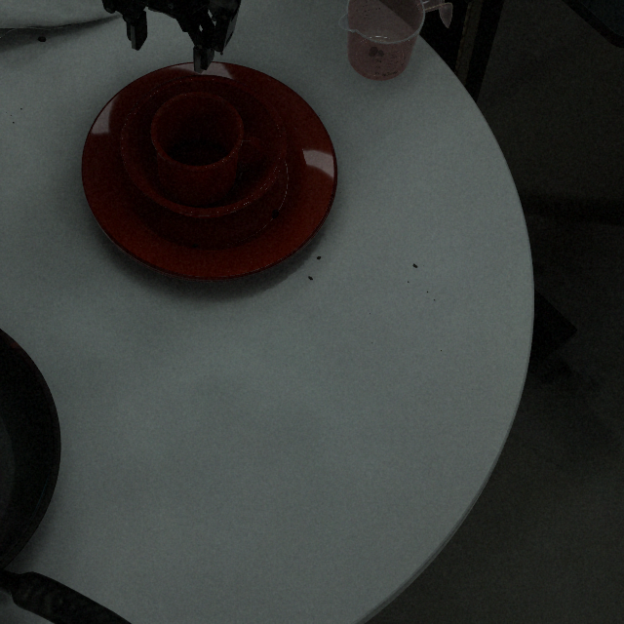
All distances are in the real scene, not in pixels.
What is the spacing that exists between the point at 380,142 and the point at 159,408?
383 millimetres

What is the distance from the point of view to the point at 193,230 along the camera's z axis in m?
1.777

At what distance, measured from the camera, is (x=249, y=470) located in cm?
167.5

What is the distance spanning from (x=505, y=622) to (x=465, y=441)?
0.755m

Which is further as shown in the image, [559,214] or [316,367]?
[559,214]

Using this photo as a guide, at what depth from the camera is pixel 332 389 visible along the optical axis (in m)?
1.720

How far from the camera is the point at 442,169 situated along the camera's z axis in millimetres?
1843

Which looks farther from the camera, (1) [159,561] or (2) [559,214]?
(2) [559,214]

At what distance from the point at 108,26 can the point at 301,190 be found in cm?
29.9

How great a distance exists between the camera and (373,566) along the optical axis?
164.0 cm

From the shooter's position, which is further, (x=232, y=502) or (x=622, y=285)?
(x=622, y=285)

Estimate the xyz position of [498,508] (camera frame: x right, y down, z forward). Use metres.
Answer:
(0.262, 0.276, 2.463)

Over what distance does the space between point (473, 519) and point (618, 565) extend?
0.691 feet

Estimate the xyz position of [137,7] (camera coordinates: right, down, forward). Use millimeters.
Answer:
(-158, -276, 1588)

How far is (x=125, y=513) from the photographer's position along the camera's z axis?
5.406 ft

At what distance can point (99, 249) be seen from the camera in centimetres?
177.3

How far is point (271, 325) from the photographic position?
1747 millimetres
